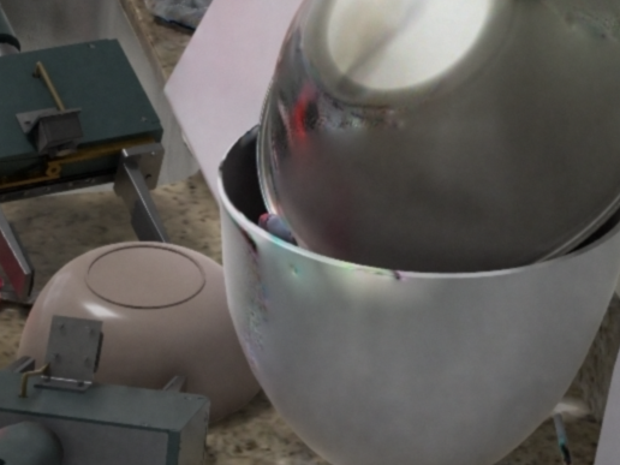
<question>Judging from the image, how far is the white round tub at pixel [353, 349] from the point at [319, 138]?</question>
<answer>0.11 meters</answer>
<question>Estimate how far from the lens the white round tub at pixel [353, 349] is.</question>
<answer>1.44 meters</answer>
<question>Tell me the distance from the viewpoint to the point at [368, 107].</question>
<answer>1.42 meters</answer>
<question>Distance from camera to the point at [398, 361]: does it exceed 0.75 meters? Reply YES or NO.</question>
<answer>YES</answer>
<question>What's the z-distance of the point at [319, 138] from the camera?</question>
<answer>1.44 meters</answer>
